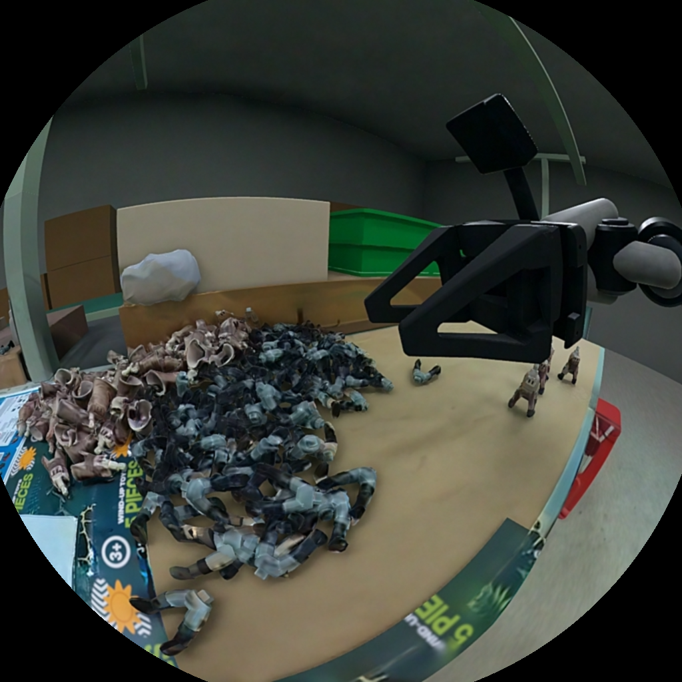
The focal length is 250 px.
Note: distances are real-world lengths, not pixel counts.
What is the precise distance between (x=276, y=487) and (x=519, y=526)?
6.68 inches

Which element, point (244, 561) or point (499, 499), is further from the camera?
point (499, 499)

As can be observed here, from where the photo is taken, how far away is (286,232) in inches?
14.66

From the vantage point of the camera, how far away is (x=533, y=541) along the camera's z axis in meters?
0.093

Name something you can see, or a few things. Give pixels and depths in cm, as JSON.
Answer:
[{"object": "printed sheet", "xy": [516, 546], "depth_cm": 9.4}, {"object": "small plastic toy component", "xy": [243, 556], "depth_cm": 9.4}]

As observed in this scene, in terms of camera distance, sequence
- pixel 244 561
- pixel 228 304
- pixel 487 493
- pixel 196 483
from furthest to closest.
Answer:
pixel 228 304 → pixel 487 493 → pixel 196 483 → pixel 244 561

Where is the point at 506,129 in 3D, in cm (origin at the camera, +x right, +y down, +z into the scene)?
(8.4, -10.7, 7.6)

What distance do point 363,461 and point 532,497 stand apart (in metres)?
0.144

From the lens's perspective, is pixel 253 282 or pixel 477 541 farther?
pixel 253 282

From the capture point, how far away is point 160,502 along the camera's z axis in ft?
0.358

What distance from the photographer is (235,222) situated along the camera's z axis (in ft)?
1.060

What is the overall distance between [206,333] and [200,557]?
0.812 feet

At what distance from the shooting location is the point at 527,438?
19.2 cm

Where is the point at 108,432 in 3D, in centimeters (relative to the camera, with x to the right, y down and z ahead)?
(-20.7, 8.1, 14.5)

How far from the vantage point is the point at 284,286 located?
15.58 inches

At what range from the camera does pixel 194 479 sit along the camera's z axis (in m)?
0.121

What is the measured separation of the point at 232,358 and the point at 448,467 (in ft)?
0.748

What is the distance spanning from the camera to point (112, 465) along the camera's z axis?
0.124 m
